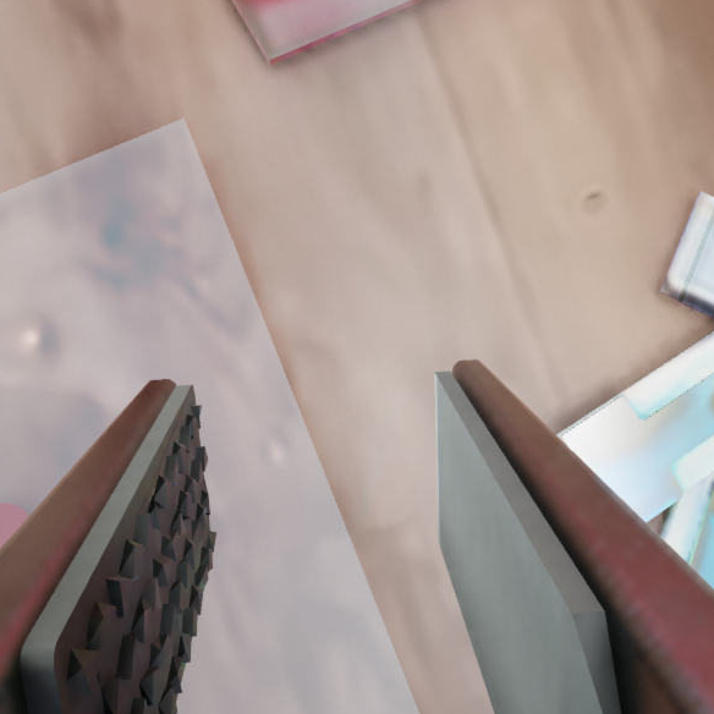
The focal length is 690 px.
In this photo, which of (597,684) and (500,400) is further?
(500,400)

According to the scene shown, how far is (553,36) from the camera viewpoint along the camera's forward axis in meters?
0.14

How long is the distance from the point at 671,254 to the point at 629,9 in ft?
0.17

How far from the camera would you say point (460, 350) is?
0.14 metres

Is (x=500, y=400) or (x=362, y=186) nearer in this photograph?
(x=500, y=400)

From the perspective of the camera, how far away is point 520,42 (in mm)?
138

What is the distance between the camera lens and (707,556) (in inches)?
5.32

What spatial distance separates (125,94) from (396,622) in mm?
112

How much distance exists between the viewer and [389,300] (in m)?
0.13

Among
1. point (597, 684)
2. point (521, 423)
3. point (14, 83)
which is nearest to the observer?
point (597, 684)

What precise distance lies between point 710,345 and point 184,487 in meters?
0.11

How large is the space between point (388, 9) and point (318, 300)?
2.28 inches

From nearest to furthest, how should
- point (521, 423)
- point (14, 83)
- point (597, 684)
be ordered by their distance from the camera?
1. point (597, 684)
2. point (521, 423)
3. point (14, 83)

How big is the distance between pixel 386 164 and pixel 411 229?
0.044 ft

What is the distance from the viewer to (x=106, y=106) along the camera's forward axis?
5.06 inches

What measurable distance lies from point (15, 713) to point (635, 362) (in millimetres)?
125

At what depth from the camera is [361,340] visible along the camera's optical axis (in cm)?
13.2

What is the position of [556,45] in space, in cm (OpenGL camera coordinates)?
(4.0, 6.3, -13.9)

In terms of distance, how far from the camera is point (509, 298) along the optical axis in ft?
0.45

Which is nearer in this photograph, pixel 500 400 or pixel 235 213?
pixel 500 400

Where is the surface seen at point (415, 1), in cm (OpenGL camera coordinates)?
(1.1, 7.0, -13.5)

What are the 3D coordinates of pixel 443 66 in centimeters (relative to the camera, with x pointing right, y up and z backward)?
(1.7, 5.8, -13.6)

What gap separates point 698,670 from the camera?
0.04 m
